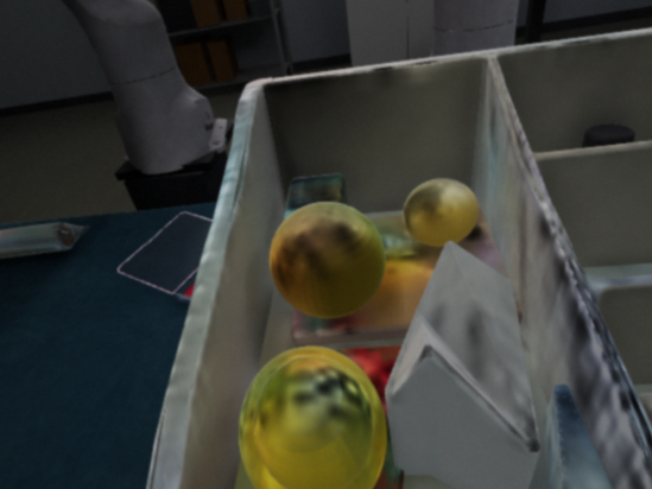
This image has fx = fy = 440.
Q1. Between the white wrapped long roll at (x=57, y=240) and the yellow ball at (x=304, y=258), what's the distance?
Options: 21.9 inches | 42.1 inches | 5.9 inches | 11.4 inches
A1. 21.9 inches

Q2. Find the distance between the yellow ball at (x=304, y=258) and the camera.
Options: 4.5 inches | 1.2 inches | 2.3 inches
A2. 4.5 inches

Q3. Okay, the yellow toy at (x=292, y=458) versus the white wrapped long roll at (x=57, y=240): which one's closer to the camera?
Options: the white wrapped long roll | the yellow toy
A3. the yellow toy

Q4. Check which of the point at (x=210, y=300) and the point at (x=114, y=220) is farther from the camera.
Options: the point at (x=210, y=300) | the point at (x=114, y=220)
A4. the point at (x=114, y=220)

